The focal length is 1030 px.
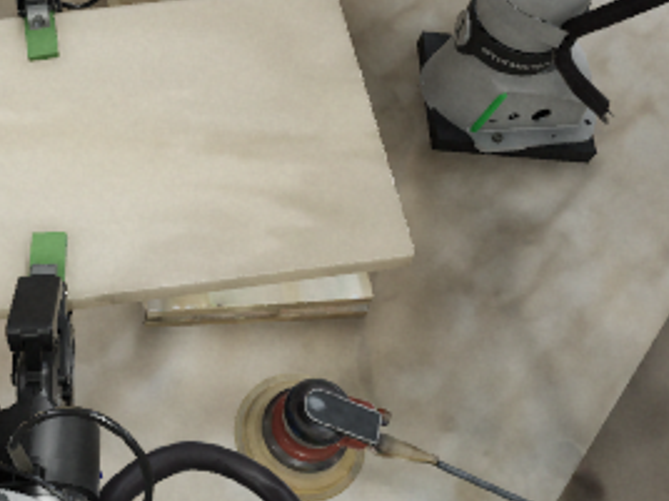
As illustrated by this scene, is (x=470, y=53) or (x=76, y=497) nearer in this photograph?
(x=76, y=497)

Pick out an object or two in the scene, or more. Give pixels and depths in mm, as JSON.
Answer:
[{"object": "board", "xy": [230, 193], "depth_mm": 702}]

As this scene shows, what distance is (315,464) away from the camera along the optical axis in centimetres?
102.2

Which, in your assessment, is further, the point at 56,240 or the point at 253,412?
the point at 253,412

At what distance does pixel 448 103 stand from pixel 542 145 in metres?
0.130

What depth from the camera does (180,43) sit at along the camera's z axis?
0.763 metres

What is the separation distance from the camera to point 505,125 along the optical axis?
129.7 centimetres

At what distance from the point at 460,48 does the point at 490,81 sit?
0.052m

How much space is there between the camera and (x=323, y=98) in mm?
752

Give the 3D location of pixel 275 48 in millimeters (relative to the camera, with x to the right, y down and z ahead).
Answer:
(-44, -151, 771)

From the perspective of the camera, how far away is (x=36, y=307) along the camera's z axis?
0.588 m

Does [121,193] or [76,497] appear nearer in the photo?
[76,497]

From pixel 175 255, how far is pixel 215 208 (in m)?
0.046

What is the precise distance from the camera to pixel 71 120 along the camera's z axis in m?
0.716

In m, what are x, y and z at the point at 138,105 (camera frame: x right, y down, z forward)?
(-0.140, -0.104, 0.730)

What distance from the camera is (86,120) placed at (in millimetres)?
717

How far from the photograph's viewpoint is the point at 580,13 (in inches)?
45.87

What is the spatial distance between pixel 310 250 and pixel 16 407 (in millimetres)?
219
